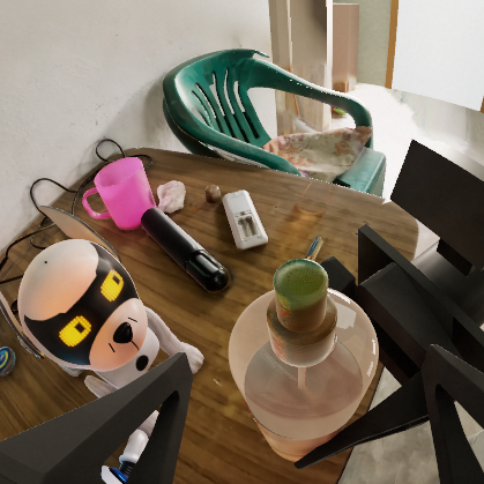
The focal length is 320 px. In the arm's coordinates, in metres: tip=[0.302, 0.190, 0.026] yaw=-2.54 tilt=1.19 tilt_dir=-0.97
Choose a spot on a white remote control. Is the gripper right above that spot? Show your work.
White remote control: pixel (245, 228)
Spot straight below the gripper: (306, 378)
Gap right in the picture ≈ -0.088 m
Gap up in the picture ≈ 0.294 m
Picture right, in the arm's axes = (cos(yaw), sin(yaw)) = (cos(-2.54), sin(-2.54)) = (-0.824, -0.566)
Picture up, in the arm's axes = (-sin(yaw), cos(yaw)) = (0.566, -0.824)
Move = gap right × picture right + gap up × picture up = -0.088 × (-0.824, -0.566) + 0.294 × (0.566, -0.824) = (0.239, -0.192) m
Goal = tip + move = (0.302, 0.190) + (0.239, -0.192) = (0.541, -0.002) m
Length of the move = √(0.239² + (-0.192)²) = 0.307 m
Lined up (within 0.02 m)? 0.307 ≥ 0.02, so no
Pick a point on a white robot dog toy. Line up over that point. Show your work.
White robot dog toy: pixel (95, 304)
Spot straight below the gripper: (306, 378)
Gap right in the picture ≈ -0.130 m
Gap up in the picture ≈ 0.044 m
Picture right, in the arm's axes = (cos(yaw), sin(yaw)) = (cos(-2.54), sin(-2.54)) = (-0.824, -0.566)
Picture up, in the arm's axes = (-sin(yaw), cos(yaw)) = (0.566, -0.824)
Move = gap right × picture right + gap up × picture up = -0.130 × (-0.824, -0.566) + 0.044 × (0.566, -0.824) = (0.132, 0.037) m
Goal = tip + move = (0.302, 0.190) + (0.132, 0.037) = (0.434, 0.227) m
Length of the move = √(0.132² + 0.037²) = 0.137 m
Lined up to begin with (within 0.02 m)? 0.137 ≥ 0.02, so no
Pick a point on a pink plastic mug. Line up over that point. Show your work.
Pink plastic mug: pixel (124, 196)
Spot straight below the gripper: (306, 378)
Gap right in the picture ≈ -0.270 m
Gap up in the picture ≈ 0.302 m
Picture right, in the arm's axes = (cos(yaw), sin(yaw)) = (cos(-2.54), sin(-2.54)) = (-0.824, -0.566)
Picture up, in the arm's axes = (-sin(yaw), cos(yaw)) = (0.566, -0.824)
Move = gap right × picture right + gap up × picture up = -0.270 × (-0.824, -0.566) + 0.302 × (0.566, -0.824) = (0.393, -0.096) m
Goal = tip + move = (0.302, 0.190) + (0.393, -0.096) = (0.695, 0.094) m
Length of the move = √(0.393² + (-0.096)²) = 0.405 m
Lined up to begin with (within 0.02 m)? 0.405 ≥ 0.02, so no
